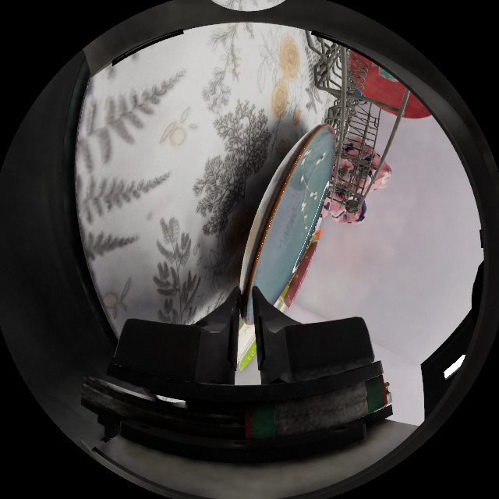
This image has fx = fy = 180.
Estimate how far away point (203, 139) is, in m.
0.067
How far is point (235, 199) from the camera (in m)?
0.111
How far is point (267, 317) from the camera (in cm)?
8.1
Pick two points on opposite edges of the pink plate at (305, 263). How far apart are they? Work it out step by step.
Physical size ~ 17.9 cm
Edges: (286, 305), (316, 237)
Size in pixels = sqrt((316 - 286)**2 + (305 - 237)**2) = 74 px
